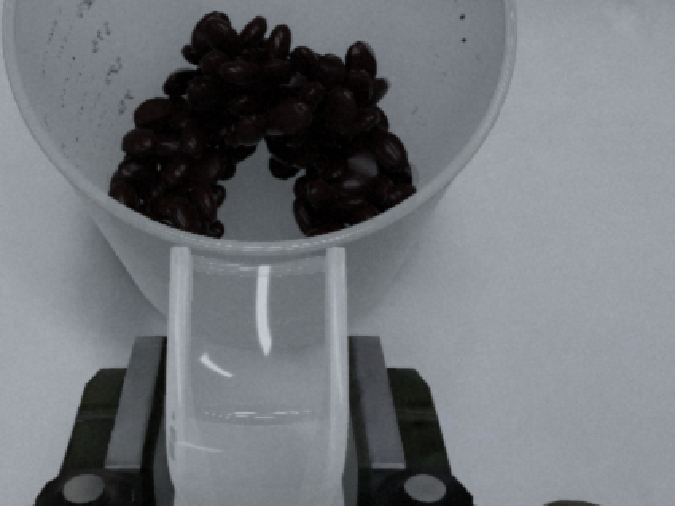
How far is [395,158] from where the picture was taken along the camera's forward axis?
24.1 centimetres

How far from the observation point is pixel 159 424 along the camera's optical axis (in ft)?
0.498

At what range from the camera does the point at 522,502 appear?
0.786 feet

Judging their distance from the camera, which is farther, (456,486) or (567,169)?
(567,169)

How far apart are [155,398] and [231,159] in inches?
3.88

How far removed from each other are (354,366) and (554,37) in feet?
0.489

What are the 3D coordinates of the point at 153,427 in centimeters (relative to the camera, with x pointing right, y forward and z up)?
(-2.6, 15.1, -2.4)

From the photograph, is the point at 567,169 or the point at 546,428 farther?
the point at 567,169

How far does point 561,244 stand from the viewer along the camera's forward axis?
0.862 feet

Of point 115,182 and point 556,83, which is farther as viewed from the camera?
point 556,83

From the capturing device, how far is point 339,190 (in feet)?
0.794

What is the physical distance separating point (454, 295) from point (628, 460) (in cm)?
5.3

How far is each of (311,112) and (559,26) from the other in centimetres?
8.8

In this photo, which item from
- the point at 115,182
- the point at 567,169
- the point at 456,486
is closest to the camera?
the point at 456,486

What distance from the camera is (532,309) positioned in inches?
10.09

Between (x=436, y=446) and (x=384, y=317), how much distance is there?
99 millimetres

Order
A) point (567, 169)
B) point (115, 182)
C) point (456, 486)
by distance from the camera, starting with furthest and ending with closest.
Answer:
point (567, 169)
point (115, 182)
point (456, 486)

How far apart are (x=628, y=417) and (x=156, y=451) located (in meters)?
0.135

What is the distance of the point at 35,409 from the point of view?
23.9 cm

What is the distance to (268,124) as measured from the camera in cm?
23.5

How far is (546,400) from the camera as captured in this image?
0.248 metres

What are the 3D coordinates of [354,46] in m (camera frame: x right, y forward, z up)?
(0.004, 0.238, 0.045)

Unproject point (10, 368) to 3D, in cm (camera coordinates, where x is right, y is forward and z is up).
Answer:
(-7.4, 24.2, -2.6)
